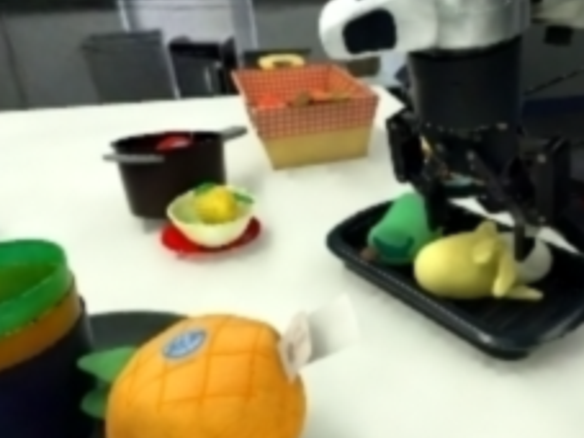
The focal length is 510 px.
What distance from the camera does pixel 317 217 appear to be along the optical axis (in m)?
0.60

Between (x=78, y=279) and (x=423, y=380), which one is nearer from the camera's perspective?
(x=423, y=380)

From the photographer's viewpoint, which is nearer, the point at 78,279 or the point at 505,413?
the point at 505,413

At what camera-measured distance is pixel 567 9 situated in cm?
29.5

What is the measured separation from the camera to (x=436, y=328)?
394mm

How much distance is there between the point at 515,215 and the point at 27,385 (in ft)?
0.98

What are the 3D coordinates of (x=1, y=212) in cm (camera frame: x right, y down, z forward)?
(-31.7, -0.9, 70.9)

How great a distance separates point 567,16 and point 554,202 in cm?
12.4

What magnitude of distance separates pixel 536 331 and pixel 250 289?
0.26 metres

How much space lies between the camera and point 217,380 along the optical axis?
237 millimetres

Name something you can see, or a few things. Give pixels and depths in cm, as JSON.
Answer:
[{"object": "dark blue cup", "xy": [32, 413], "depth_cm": 31.0}, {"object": "red checkered basket", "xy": [343, 127], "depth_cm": 72.3}, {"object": "orange plush pineapple", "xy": [199, 398], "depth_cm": 23.1}, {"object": "yellow plush banana", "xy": [492, 274], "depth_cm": 38.9}, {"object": "small cream bowl", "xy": [186, 207], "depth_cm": 57.5}]

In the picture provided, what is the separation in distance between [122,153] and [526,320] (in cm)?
43.9

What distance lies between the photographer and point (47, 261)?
1.129 ft

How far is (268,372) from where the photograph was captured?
0.799ft

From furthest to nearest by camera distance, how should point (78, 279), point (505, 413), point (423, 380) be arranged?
point (78, 279) > point (423, 380) > point (505, 413)

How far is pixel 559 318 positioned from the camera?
333 mm

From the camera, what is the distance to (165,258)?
0.56 metres

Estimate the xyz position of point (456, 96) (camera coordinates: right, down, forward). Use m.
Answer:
(0.105, -0.075, 0.293)
